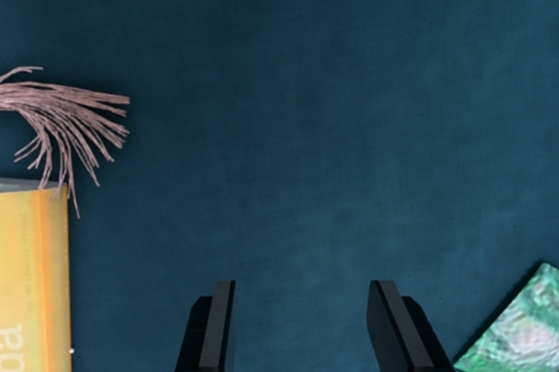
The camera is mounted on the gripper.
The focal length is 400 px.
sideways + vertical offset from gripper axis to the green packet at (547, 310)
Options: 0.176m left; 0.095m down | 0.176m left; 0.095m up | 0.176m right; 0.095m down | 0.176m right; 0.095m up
0.176m right; 0.095m down
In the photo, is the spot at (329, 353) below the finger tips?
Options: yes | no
yes
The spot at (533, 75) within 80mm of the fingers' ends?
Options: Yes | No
No
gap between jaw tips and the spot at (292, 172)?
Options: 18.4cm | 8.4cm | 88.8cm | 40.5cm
8.4cm
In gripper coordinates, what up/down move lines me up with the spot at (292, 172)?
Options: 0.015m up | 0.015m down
0.015m up
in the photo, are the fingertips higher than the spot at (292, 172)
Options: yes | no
no
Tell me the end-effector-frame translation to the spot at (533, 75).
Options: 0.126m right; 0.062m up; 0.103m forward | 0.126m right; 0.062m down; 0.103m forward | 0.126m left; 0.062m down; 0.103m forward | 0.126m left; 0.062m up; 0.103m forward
0.126m right; 0.062m up; 0.103m forward
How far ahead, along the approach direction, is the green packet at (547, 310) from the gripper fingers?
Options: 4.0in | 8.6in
4.0in
